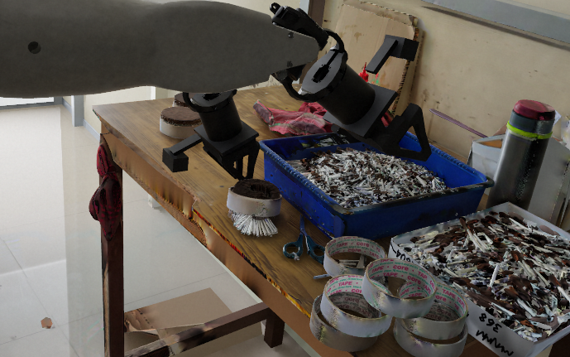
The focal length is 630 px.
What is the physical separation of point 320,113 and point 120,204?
1.481ft

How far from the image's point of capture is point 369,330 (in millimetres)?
687

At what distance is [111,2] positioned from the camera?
0.581 m

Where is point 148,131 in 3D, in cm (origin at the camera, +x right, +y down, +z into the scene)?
(-26.3, -9.2, 122.1)

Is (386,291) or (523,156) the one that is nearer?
(386,291)

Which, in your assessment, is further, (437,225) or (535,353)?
(437,225)

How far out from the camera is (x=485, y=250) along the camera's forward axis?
2.828ft

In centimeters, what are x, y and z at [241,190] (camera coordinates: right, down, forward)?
(-6.5, 1.7, 95.2)

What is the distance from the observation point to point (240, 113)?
4.491ft

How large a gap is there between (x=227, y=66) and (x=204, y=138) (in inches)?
14.04

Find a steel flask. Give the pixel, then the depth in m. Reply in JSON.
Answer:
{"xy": [524, 148], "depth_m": 0.969}

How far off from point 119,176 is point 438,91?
0.697 m

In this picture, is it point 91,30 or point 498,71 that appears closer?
point 91,30

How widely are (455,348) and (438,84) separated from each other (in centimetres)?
73.3

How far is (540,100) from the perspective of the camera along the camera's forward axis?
1.119m

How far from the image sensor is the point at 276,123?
123.4 centimetres

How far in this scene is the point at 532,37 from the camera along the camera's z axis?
1.112 metres

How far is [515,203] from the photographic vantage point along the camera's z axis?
3.305ft
